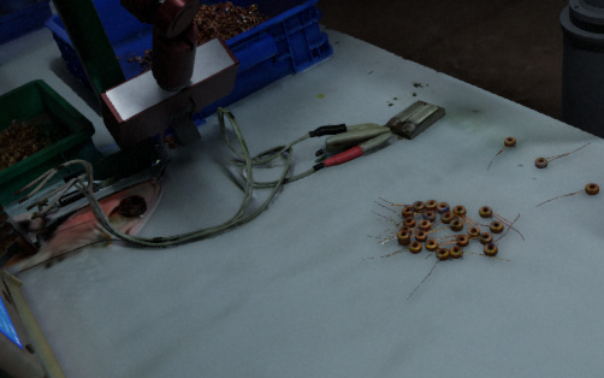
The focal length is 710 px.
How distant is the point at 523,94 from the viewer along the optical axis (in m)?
2.213

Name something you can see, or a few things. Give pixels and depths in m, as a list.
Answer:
- rectangular block (421, 118): 0.863 m
- beige test clip (369, 133): 0.850 m
- pink pouch (84, 220): 0.854 m

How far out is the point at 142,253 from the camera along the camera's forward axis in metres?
0.800

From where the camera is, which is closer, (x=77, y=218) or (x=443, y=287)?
(x=443, y=287)

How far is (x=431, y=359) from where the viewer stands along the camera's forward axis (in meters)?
0.598

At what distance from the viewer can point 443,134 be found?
2.797 feet

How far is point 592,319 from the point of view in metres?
0.593

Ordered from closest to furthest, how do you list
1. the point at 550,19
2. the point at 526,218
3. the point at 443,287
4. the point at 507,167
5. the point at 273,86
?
the point at 443,287 → the point at 526,218 → the point at 507,167 → the point at 273,86 → the point at 550,19

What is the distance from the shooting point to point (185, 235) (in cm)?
79.9

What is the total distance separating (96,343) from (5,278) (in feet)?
0.503

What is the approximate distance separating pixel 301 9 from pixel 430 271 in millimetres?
490

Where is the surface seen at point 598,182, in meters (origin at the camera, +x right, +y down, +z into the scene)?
(0.302, -0.007, 0.724)

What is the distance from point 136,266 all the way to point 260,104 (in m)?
0.333

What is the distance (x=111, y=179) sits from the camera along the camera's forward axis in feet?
2.994

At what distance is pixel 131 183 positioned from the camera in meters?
0.890

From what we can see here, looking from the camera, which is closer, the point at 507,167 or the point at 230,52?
the point at 507,167

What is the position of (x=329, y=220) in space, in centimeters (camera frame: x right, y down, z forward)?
(2.9, 3.4, 77.1)

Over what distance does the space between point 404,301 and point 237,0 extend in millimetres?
790
